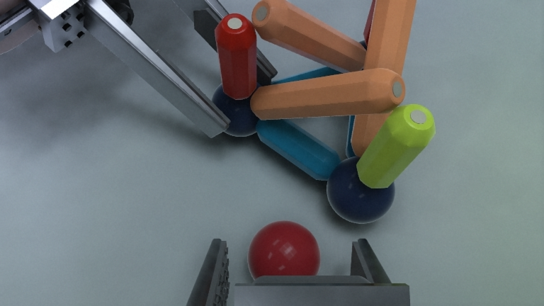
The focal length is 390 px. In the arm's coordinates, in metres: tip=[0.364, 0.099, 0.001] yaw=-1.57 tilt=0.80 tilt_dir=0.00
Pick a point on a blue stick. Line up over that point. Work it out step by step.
Blue stick: pixel (294, 144)
Where the gripper would land: (287, 275)
Error right in the picture ≈ 0.004 m
Error up in the picture ≈ 0.061 m
Picture right, in the arm's axes = (cos(yaw), sin(yaw)) = (cos(-1.57), sin(-1.57)) = (0.001, -1.000)
Picture up, in the arm's axes = (-sin(yaw), cos(yaw)) = (1.000, 0.001)
Move = error right * picture right + error up * picture up = 0.004 * (0.001, -1.000) + 0.061 * (1.000, 0.001) = (0.061, -0.004) m
New position = tip + move = (0.364, 0.099) + (0.061, -0.004) = (0.425, 0.095) m
Length of the move = sqrt(0.061^2 + (-0.004)^2) = 0.061 m
Lined up before moving (within 0.02 m)? 0.061 >= 0.02, so no
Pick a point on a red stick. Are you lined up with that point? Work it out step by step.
Red stick: pixel (233, 76)
Where the gripper would land: (287, 275)
Error right in the picture ≈ -0.026 m
Error up in the picture ≈ 0.077 m
Picture right, in the arm's axes = (cos(yaw), sin(yaw)) = (cos(-1.57), sin(-1.57)) = (0.001, -1.000)
Picture up, in the arm's axes = (-sin(yaw), cos(yaw)) = (1.000, 0.001)
Move = error right * picture right + error up * picture up = -0.026 * (0.001, -1.000) + 0.077 * (1.000, 0.001) = (0.077, 0.026) m
New position = tip + move = (0.364, 0.099) + (0.077, 0.026) = (0.441, 0.125) m
Length of the move = sqrt(0.077^2 + 0.026^2) = 0.081 m
Lined up (within 0.02 m)? 0.081 >= 0.02, so no
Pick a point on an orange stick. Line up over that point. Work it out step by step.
Orange stick: pixel (321, 92)
Where the gripper would land: (287, 275)
Error right in the picture ≈ 0.013 m
Error up in the picture ≈ 0.060 m
Picture right, in the arm's axes = (cos(yaw), sin(yaw)) = (cos(-1.57), sin(-1.57)) = (0.001, -1.000)
Picture up, in the arm's axes = (-sin(yaw), cos(yaw)) = (1.000, 0.001)
Move = error right * picture right + error up * picture up = 0.013 * (0.001, -1.000) + 0.060 * (1.000, 0.001) = (0.060, -0.013) m
New position = tip + move = (0.364, 0.099) + (0.060, -0.013) = (0.424, 0.086) m
Length of the move = sqrt(0.060^2 + (-0.013)^2) = 0.061 m
Lined up before moving (within 0.02 m)? 0.061 >= 0.02, so no
